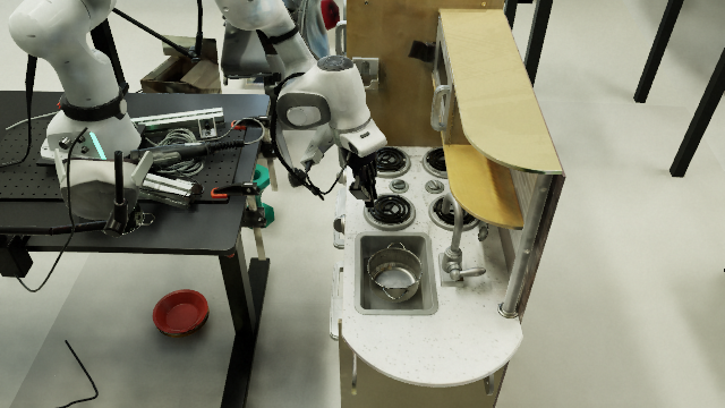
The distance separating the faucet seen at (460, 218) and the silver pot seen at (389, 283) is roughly 28cm.
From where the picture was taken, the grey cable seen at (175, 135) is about 150cm away.
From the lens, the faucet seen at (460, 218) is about 131cm away.
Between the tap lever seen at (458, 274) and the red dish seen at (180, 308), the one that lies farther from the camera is the red dish.
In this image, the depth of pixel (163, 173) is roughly 144cm.
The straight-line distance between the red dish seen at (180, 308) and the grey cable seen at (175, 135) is 75cm.
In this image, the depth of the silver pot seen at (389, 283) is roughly 148cm.
